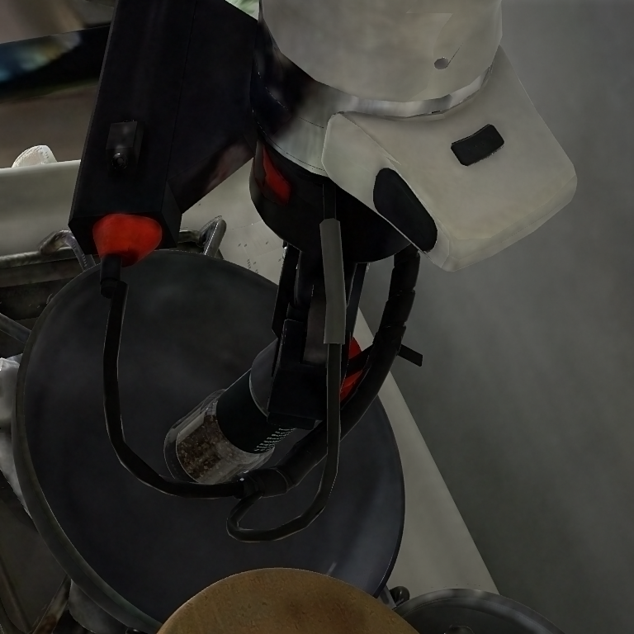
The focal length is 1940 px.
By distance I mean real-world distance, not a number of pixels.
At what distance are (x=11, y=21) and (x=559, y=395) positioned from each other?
1.474 meters

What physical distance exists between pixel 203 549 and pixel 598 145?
0.948 feet

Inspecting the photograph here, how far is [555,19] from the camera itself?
3.294ft

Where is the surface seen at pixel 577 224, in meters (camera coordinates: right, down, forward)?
(0.136, -0.048, 1.013)

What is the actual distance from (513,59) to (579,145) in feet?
0.210

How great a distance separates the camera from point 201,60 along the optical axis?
739 mm

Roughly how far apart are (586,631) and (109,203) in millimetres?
466

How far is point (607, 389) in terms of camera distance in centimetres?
101.4

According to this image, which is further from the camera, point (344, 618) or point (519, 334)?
point (519, 334)

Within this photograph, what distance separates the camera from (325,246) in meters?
0.712

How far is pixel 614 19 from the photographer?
0.974 m

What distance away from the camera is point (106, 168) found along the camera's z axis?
71.0 centimetres

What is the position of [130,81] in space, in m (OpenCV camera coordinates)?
(-0.071, -0.089, 0.737)

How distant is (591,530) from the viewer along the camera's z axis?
3.403ft

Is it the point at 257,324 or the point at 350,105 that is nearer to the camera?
the point at 350,105

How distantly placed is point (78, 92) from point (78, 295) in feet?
4.872

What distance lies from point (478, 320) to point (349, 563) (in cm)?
19.4

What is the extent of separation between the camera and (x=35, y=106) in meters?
2.318

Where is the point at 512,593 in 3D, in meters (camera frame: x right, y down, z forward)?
(0.110, 0.155, 1.091)

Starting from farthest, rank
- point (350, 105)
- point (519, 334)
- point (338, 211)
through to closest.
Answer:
point (519, 334) → point (338, 211) → point (350, 105)

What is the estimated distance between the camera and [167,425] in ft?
3.103

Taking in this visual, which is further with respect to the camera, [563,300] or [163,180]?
[563,300]

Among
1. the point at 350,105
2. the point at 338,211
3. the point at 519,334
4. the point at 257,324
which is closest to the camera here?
the point at 350,105
